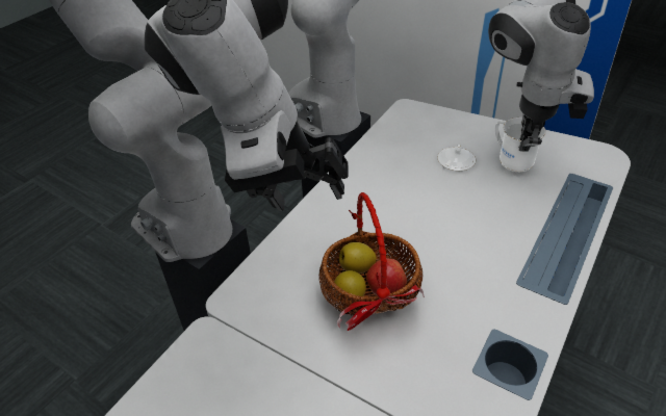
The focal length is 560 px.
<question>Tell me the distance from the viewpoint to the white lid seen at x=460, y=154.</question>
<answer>Approx. 132 cm.</answer>
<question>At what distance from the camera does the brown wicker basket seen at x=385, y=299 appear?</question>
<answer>Approx. 93 cm.</answer>
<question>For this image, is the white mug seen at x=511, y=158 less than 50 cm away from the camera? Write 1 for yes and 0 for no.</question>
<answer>0</answer>
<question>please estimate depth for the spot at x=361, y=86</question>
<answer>Approx. 204 cm.</answer>
